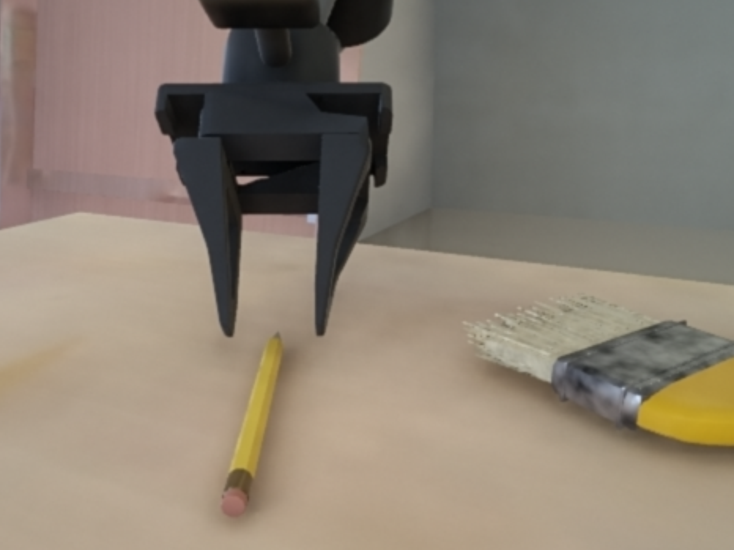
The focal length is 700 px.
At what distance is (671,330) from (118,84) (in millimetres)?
1749

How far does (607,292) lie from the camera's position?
391mm

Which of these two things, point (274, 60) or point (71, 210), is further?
point (71, 210)

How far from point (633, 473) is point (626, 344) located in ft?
0.210

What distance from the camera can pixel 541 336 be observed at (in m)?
0.277

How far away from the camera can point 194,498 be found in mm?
203

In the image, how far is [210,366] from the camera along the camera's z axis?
11.59 inches

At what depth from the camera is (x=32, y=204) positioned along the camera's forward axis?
195.1 cm

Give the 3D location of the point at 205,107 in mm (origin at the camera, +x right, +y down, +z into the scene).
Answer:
(-68, -70, 295)

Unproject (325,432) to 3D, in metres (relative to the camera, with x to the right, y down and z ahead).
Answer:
(-0.014, 0.054, 0.240)

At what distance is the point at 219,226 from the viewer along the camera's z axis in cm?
28.4

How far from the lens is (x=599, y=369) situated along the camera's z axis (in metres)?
0.246

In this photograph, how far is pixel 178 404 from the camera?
26.1 cm

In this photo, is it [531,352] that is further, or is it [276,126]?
[276,126]

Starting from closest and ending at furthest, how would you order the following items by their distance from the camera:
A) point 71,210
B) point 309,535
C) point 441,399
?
point 309,535 → point 441,399 → point 71,210

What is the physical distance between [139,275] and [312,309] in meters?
0.129

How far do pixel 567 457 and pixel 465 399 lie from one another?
0.162 ft
